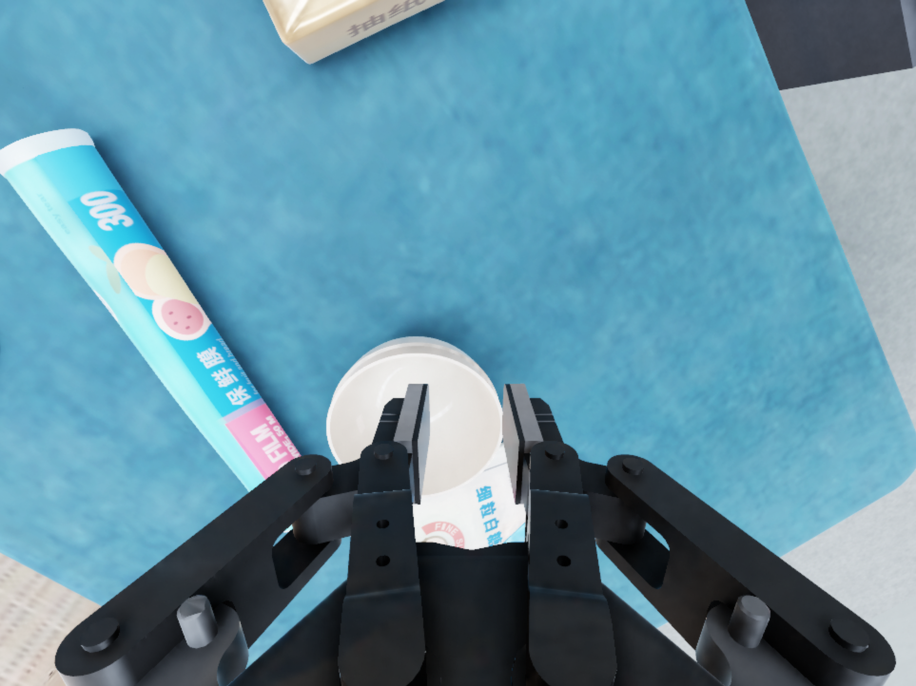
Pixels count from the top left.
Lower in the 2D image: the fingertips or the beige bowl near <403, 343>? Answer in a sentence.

In the 2D image, the fingertips appear lower than the beige bowl near <403, 343>.

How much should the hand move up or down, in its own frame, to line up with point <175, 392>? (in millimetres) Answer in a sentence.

For the arm to point straight at point <175, 392>, its up/down shift in the end effector's frame is 69 mm down.

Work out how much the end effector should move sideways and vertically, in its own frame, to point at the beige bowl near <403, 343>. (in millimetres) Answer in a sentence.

In the gripper's own frame, pointing the fingers straight at the beige bowl near <403, 343> calls for a shift of 39 mm left and 33 mm down.

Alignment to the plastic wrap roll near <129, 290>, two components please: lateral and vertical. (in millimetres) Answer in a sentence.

Lining up the fingers on the plastic wrap roll means moving them 204 mm left and 4 mm up.

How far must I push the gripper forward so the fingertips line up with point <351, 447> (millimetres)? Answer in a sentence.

Moving straight along its axis, the tool tip reaches the level of point <351, 447> after 147 mm.

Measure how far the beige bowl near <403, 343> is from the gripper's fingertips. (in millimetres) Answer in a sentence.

Measured at the fingertips, my distance to the beige bowl near <403, 343> is 153 mm.

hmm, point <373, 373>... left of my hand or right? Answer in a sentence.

Compared with the jaws, point <373, 373> is off to the left.

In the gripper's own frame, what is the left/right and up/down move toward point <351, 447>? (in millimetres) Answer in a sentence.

Aligning the claw with point <351, 447> in the gripper frame takes 81 mm left and 115 mm down.

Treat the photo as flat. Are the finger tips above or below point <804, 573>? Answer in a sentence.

In the photo, the finger tips are above point <804, 573>.

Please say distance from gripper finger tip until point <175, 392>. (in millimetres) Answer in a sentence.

The distance separating point <175, 392> from the fingertips is 252 mm.

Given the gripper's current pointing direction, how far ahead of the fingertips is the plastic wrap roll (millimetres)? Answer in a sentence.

The axial distance from the jaws to the plastic wrap roll is 142 mm.

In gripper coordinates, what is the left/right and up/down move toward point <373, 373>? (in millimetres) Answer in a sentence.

To center point <373, 373> on the tool axis, the gripper moves 67 mm left and 70 mm down.

